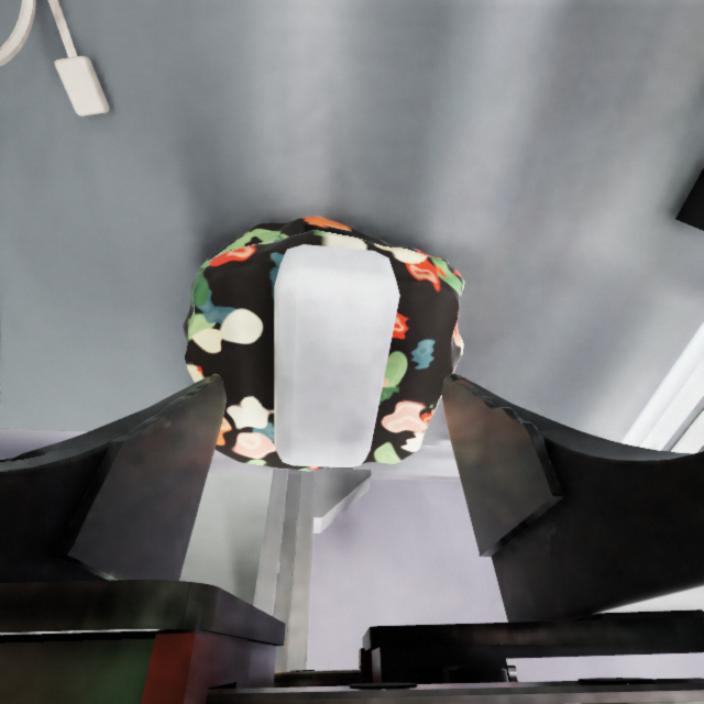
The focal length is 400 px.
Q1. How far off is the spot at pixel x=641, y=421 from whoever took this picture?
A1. Around 27.6 cm.

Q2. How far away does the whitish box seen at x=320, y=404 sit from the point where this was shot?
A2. The camera is 14.4 cm from the whitish box seen at x=320, y=404.

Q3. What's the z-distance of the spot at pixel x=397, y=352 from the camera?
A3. The camera is 17.1 cm from the spot at pixel x=397, y=352.

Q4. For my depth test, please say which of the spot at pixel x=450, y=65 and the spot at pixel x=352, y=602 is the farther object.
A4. The spot at pixel x=352, y=602, it's more distant.

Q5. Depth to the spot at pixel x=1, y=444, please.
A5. The camera is 26.1 cm from the spot at pixel x=1, y=444.

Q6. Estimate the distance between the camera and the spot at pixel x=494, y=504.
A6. It's 10.8 cm away.

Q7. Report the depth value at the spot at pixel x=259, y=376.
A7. The camera is 17.5 cm from the spot at pixel x=259, y=376.

